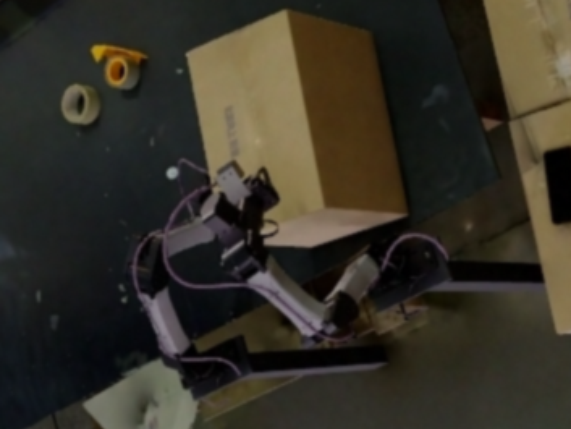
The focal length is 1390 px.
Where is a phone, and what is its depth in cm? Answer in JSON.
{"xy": [563, 211], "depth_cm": 302.5}
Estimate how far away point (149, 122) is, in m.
3.669
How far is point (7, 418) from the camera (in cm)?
402.5
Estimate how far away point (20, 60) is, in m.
3.961
